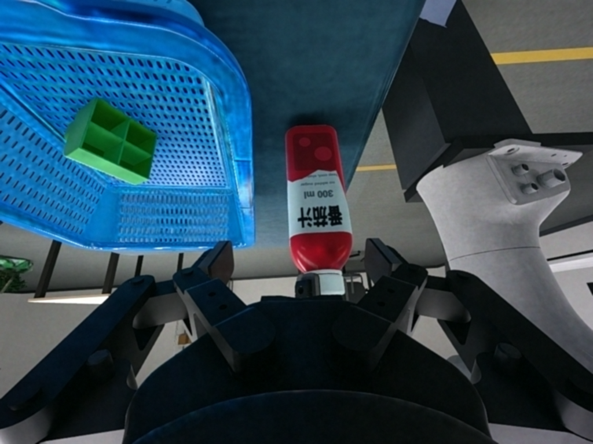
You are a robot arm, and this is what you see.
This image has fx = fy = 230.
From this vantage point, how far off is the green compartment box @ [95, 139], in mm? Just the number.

235

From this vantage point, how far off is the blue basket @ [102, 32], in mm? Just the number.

91

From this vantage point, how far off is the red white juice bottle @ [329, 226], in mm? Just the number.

213

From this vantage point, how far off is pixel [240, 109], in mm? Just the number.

130

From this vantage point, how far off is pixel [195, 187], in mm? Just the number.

394

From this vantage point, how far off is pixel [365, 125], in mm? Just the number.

290

